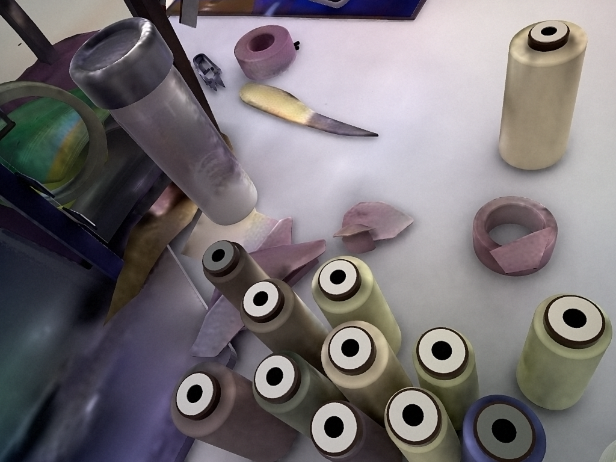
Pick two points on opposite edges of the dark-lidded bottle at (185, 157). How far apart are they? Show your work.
Actual span ≈ 6.5 cm
Edge pixels: (164, 172), (220, 134)
Span in pixels = sqrt((220 - 164)^2 + (172 - 134)^2) = 68 px
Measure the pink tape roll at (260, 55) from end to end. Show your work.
Actual span ≈ 8.1 cm
Edge pixels: (239, 65), (291, 39)
Span in pixels = sqrt((291 - 239)^2 + (65 - 39)^2) = 58 px
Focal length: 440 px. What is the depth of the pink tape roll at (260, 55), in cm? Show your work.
Depth = focal length * actual span / span in pixels = 440 * 8.1 / 58 = 61.4 cm
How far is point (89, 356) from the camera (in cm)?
44.0
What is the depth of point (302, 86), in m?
0.59
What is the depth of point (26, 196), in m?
0.37
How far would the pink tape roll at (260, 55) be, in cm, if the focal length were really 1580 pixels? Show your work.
Depth = focal length * actual span / span in pixels = 1580 * 8.1 / 58 = 220.7 cm
